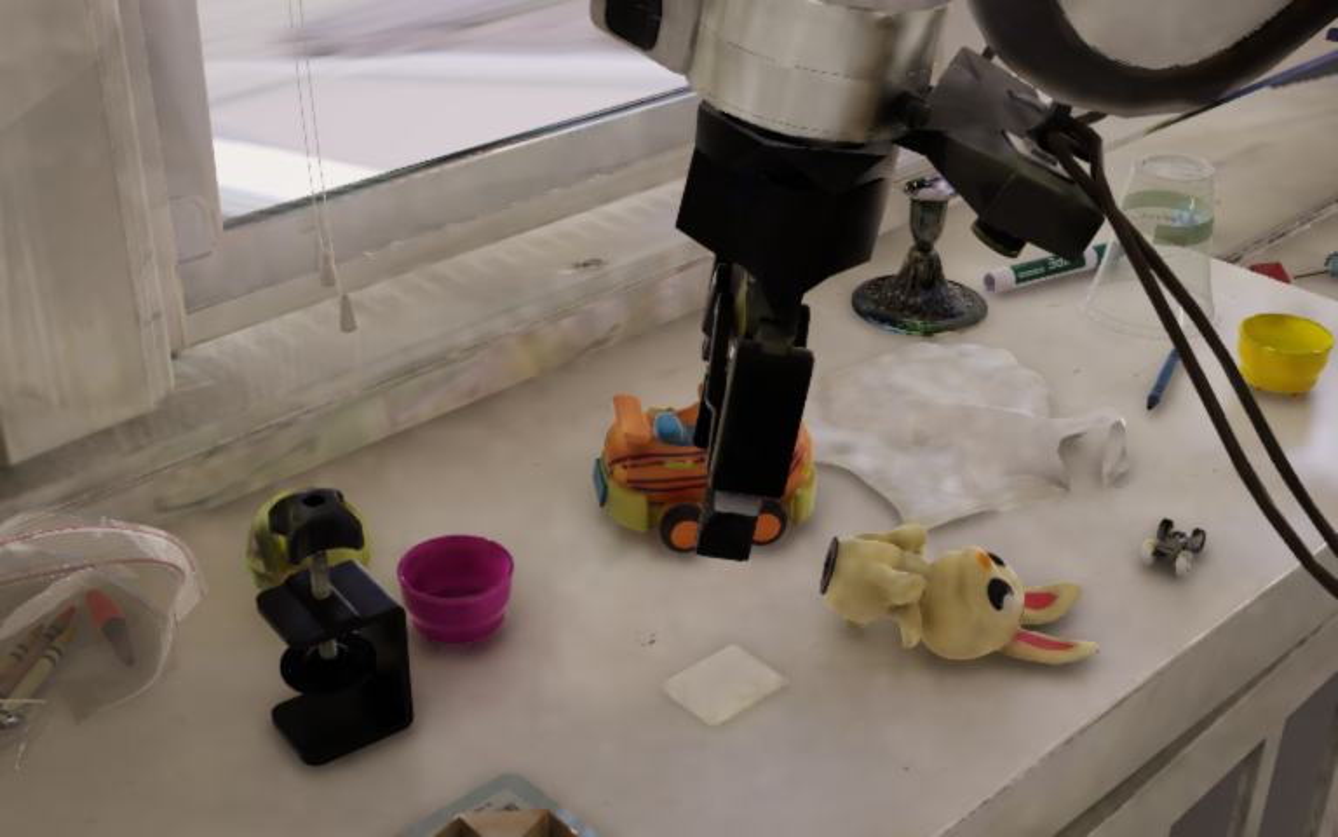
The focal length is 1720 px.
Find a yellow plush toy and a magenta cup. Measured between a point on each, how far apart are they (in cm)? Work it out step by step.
Yellow plush toy: at (964, 619), depth ≈ 82.7 cm
Magenta cup: at (462, 604), depth ≈ 83.1 cm
Gap across the image ≈ 24.2 cm
Depth gap = 83.1 - 82.7 = 0.4 cm
Distance = √(gap across the image² + depth gap²) = √(24.2² + 0.4²) = 24.2 cm
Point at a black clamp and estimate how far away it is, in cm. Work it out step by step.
Position in the image: (344, 714)
Edges: (275, 632), (405, 615)
Size in pixels = √((405 - 275)² + (632 - 615)²) = 131 px
Actual size ≈ 5.8 cm
Depth = focal length · actual size / size in pixels = 1720 · 5.8 / 131 = 76.2 cm
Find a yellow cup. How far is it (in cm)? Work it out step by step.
Position in the image: (1263, 339)
Edges: (1237, 346), (1327, 361)
Size in pixels = √((1327 - 1237)² + (361 - 346)²) = 91 px
Actual size ≈ 5.4 cm
Depth = focal length · actual size / size in pixels = 1720 · 5.4 / 91 = 102.1 cm
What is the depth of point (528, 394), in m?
1.080
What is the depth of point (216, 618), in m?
0.874
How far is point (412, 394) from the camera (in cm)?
103.5
